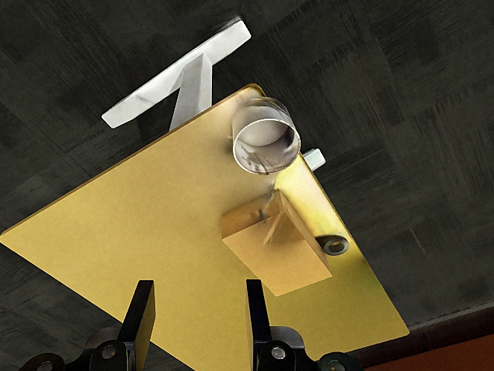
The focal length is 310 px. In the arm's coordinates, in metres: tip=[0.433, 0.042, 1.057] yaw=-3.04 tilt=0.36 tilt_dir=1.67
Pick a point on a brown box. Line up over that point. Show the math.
Brown box: pixel (263, 218)
Where the gripper would land: (214, 0)
Error right in the picture ~ 0.088 m
Error up in the picture ~ -0.245 m
Picture right, in the arm's axes = (cos(yaw), sin(yaw)) = (cos(-3.04), sin(-3.04)) = (-0.995, -0.101)
Picture up, in the arm's axes = (-sin(yaw), cos(yaw)) = (0.101, -0.995)
Move = error right * picture right + error up * picture up = 0.088 * (-0.995, -0.101) + (-0.245) * (0.101, -0.995) = (-0.112, 0.235) m
New position = tip + move = (0.433, 0.042) + (-0.112, 0.235) = (0.321, 0.277) m
Distance to move = sqrt((-0.112)**2 + 0.235**2) = 0.260 m
Lined up before the move (within 0.02 m)? 0.260 >= 0.02, so no
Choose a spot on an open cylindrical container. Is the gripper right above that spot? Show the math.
Open cylindrical container: pixel (271, 121)
Where the gripper would land: (214, 0)
Error right in the picture ~ 0.094 m
Error up in the picture ~ -0.087 m
Picture right, in the arm's axes = (cos(yaw), sin(yaw)) = (cos(-3.04), sin(-3.04)) = (-0.995, -0.101)
Picture up, in the arm's axes = (-sin(yaw), cos(yaw)) = (0.101, -0.995)
Move = error right * picture right + error up * picture up = 0.094 * (-0.995, -0.101) + (-0.087) * (0.101, -0.995) = (-0.102, 0.077) m
New position = tip + move = (0.433, 0.042) + (-0.102, 0.077) = (0.331, 0.119) m
Distance to move = sqrt((-0.102)**2 + 0.077**2) = 0.128 m
Lined up (within 0.02 m)? 0.128 >= 0.02, so no
